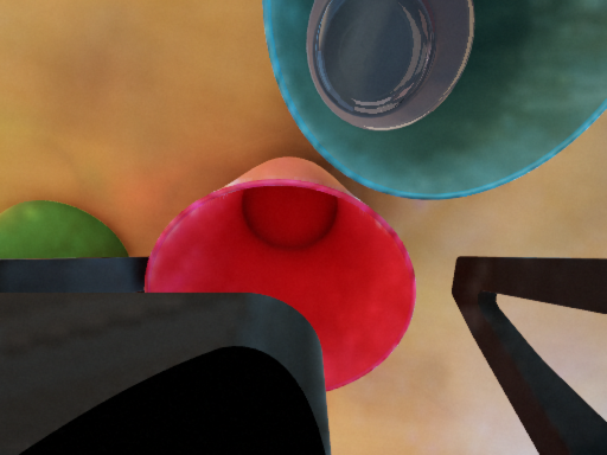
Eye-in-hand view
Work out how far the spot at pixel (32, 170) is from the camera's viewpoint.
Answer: ~15.0 cm
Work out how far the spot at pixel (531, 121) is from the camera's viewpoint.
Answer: ~7.5 cm
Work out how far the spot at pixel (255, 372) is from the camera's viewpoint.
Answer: ~2.4 cm
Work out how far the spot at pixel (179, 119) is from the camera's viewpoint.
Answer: ~14.1 cm
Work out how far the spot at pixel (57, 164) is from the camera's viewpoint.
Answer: ~14.9 cm
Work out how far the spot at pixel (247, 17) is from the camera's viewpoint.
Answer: ~12.4 cm
